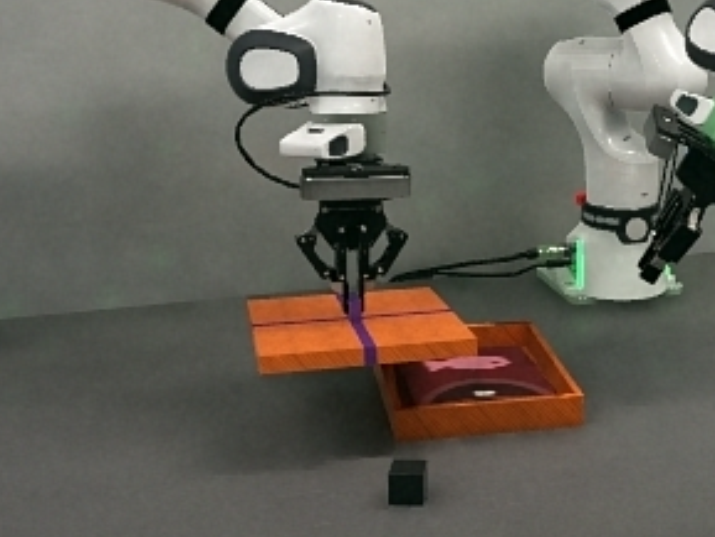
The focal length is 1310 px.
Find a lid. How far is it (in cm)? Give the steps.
Location: (308, 332)
Edge pixels: (252, 337), (462, 322)
Size in pixels = √((462 − 252)² + (337 − 322)²) = 211 px
Actual size ≈ 23.9 cm
Depth = focal length × actual size ÷ size in pixels = 1310 × 23.9 ÷ 211 = 148.4 cm
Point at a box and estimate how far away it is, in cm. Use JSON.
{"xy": [466, 424], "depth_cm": 154.0}
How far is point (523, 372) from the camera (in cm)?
167.6
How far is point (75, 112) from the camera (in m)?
1.943
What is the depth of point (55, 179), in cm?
195.7
